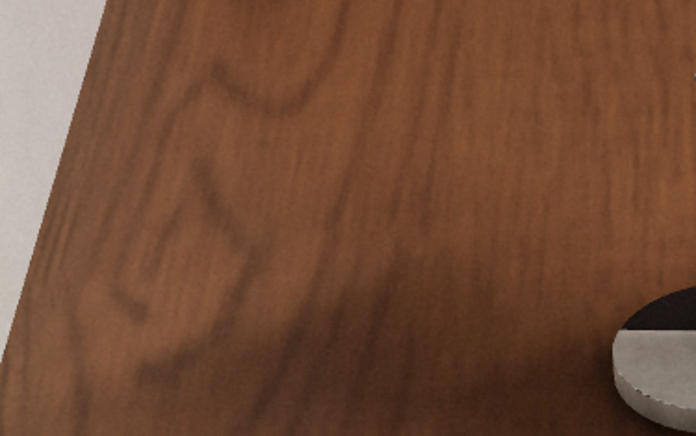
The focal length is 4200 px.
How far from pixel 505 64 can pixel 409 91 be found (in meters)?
0.04

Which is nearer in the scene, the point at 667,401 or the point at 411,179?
the point at 667,401

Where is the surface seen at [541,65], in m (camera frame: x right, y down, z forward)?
(0.077, -0.061, 1.679)

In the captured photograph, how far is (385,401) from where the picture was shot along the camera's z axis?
58.24 inches

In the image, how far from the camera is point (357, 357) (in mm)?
1506

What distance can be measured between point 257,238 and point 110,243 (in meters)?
0.06

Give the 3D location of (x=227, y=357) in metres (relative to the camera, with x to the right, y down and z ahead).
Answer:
(-0.043, 0.050, 1.516)

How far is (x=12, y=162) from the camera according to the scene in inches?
61.54

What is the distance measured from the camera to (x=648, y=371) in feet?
4.79

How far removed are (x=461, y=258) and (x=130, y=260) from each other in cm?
12.6

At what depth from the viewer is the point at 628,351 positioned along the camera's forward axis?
1.47m

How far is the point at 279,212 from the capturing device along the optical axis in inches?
63.02

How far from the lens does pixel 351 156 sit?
1632mm

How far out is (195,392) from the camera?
149.7 centimetres

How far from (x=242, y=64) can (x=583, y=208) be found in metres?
0.19

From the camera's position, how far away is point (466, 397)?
4.843 ft

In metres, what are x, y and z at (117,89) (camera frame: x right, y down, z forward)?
(-0.093, -0.052, 1.698)

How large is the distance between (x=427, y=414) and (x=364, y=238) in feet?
0.41

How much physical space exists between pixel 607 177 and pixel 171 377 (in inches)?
7.85

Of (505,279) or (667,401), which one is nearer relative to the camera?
(667,401)
